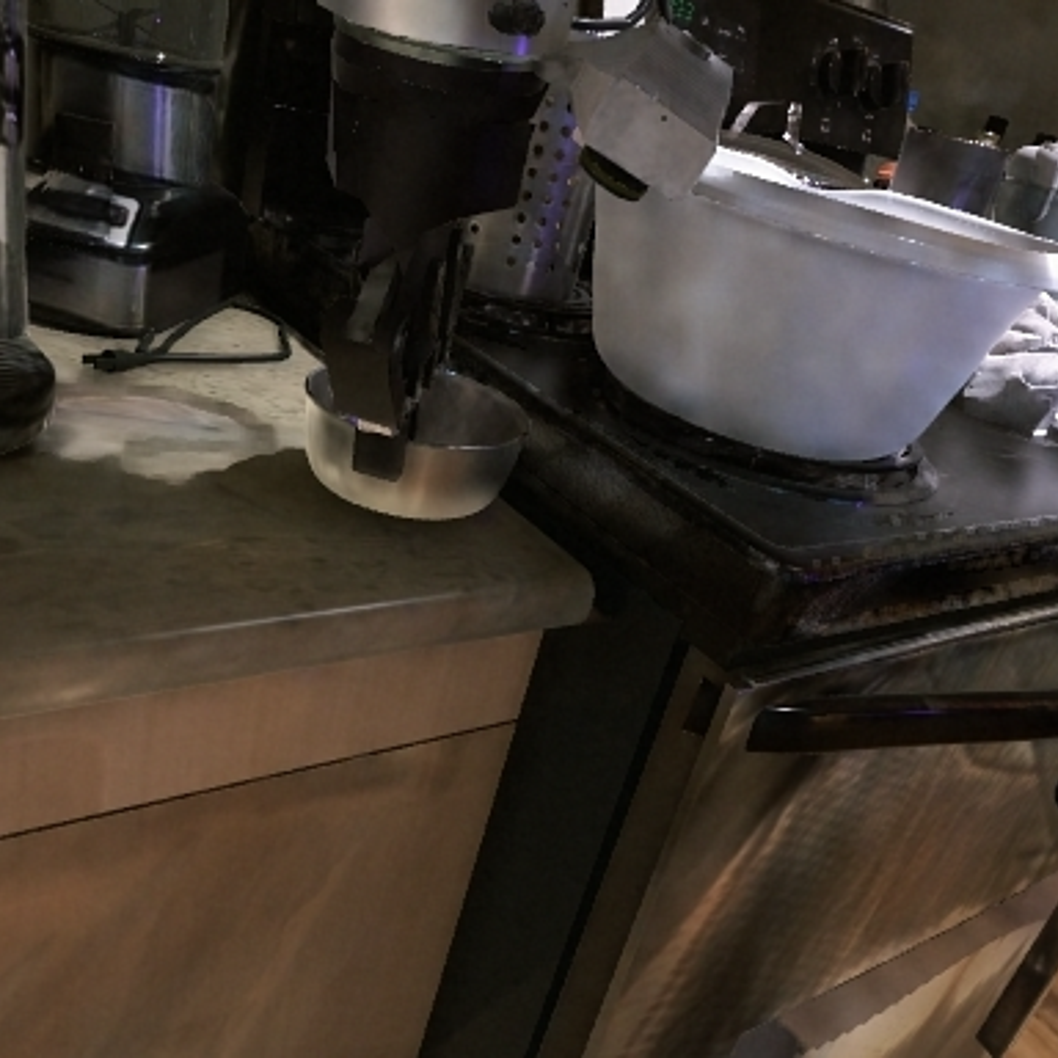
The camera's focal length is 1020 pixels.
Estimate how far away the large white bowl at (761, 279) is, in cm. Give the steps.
Real size ≈ 20.4 cm
Opposite edges: (592, 259), (983, 359)
Apparent size = √((983 − 592)² + (359 − 259)²) = 404 px
Distance from the camera = focal length × real size / apparent size = 1020 × 20.4 / 404 = 51.5 cm
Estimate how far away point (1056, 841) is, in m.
0.80
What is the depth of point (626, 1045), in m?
0.55
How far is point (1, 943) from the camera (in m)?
0.45
